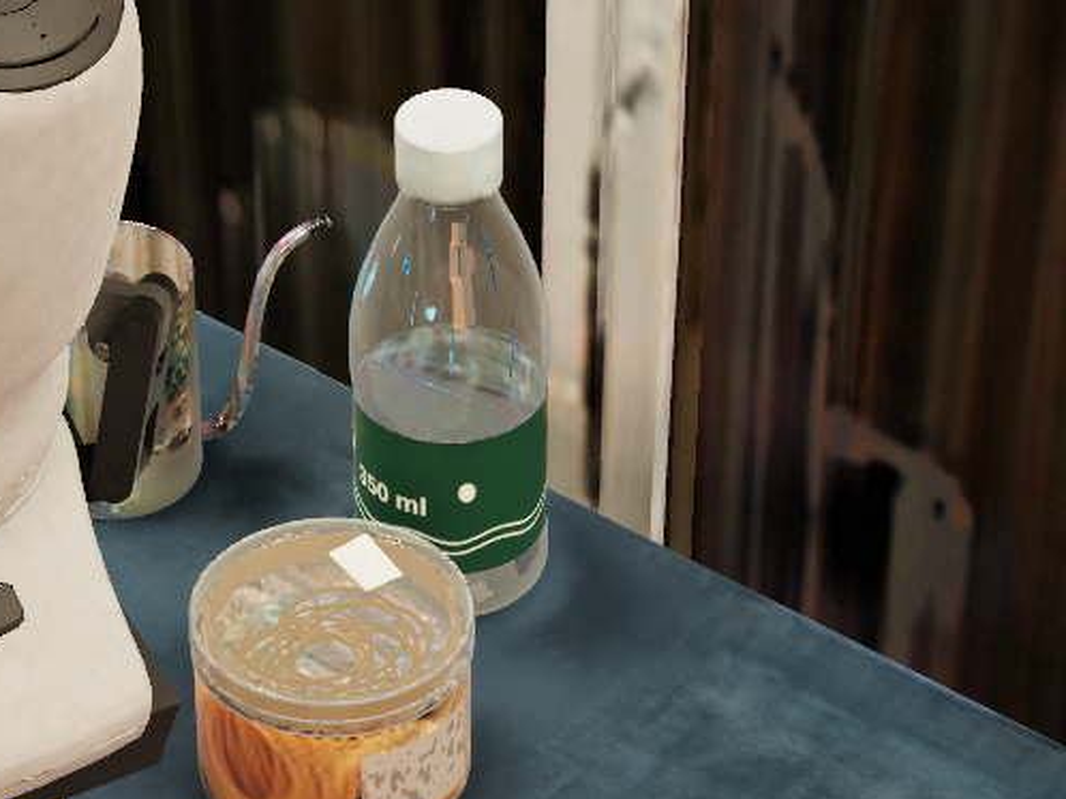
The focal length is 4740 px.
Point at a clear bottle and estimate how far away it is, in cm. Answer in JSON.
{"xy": [450, 279], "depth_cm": 139.0}
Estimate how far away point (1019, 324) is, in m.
1.543
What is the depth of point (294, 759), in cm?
136.6
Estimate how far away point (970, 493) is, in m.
1.595
